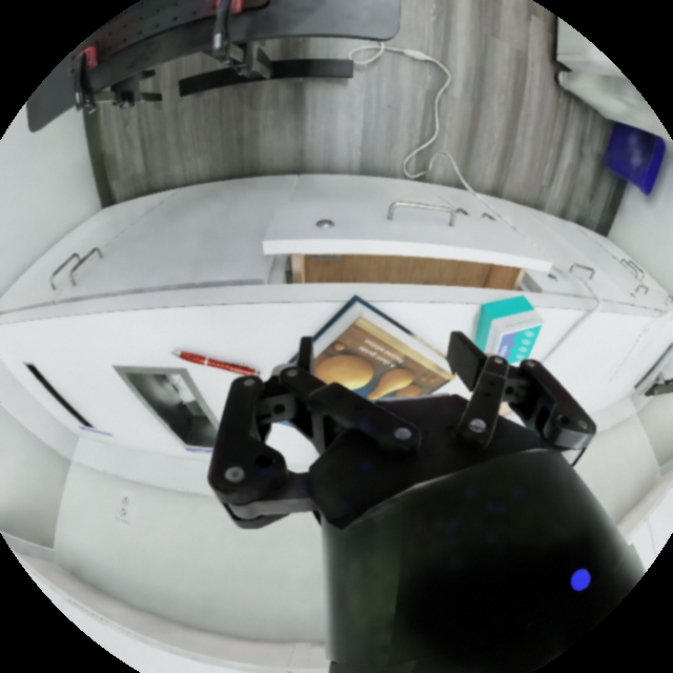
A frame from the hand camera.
Q: Which is closer: the spot at pixel (68, 335), the spot at pixel (423, 498)?
A: the spot at pixel (423, 498)
Q: Estimate depth: the spot at pixel (163, 551).
A: about 47.4 cm
Q: Next: the spot at pixel (89, 509) or the spot at pixel (56, 302), which is closer to the camera?
A: the spot at pixel (56, 302)
Q: Estimate how far from the lens the spot at pixel (527, 157) is.
A: about 82.1 cm
